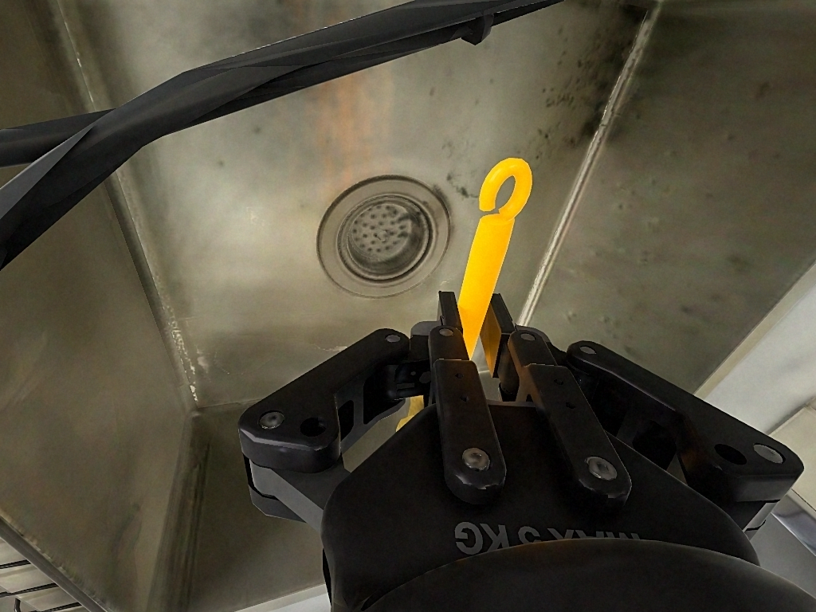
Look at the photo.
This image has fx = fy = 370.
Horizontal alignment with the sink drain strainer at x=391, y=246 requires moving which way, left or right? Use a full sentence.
Relative to my fingers, the sink drain strainer at x=391, y=246 is on my left.
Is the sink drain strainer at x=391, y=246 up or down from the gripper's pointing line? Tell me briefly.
Go down.
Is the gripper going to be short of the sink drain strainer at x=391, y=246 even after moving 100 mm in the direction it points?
Yep.
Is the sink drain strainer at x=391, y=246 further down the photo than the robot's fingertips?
Nope.
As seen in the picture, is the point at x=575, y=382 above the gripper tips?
Nope.
